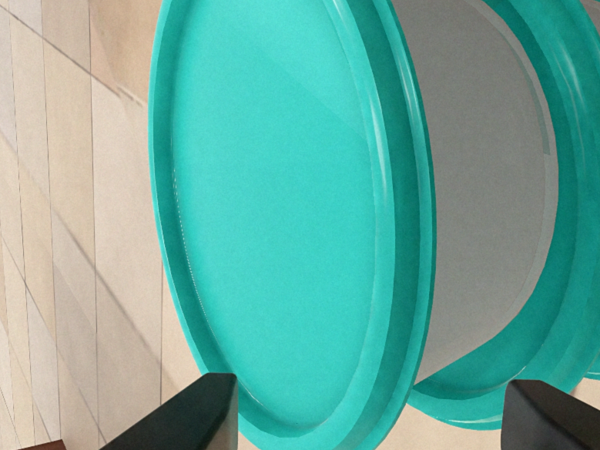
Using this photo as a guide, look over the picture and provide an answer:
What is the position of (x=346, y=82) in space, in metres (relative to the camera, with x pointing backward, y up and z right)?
(-0.168, 0.029, 0.010)

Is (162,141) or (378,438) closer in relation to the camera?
(378,438)

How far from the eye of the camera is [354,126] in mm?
168

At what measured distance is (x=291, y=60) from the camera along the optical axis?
7.38 inches

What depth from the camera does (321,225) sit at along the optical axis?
0.18m

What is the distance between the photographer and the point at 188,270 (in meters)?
0.26

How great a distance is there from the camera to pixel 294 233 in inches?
7.73

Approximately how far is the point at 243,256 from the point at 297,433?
0.169ft

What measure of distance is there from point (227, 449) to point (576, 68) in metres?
0.13

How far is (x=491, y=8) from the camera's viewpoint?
0.21 m

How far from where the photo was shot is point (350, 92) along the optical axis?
0.17m

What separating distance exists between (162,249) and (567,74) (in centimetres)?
13.8

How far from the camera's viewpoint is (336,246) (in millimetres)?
180

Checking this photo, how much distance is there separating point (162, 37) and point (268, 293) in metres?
0.09

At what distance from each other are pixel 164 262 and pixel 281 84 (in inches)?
3.66

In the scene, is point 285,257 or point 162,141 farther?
point 162,141

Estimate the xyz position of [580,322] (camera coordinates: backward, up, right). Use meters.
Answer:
(-0.188, -0.022, 0.064)

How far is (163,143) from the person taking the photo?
26.1cm

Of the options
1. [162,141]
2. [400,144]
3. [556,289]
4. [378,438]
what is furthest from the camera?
[162,141]

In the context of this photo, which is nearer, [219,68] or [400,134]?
[400,134]

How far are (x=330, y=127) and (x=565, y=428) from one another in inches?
4.00

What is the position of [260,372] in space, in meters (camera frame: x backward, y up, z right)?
(-0.224, -0.040, -0.011)

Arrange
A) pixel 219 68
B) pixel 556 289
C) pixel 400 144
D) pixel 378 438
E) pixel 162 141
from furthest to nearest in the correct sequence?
1. pixel 162 141
2. pixel 219 68
3. pixel 556 289
4. pixel 378 438
5. pixel 400 144
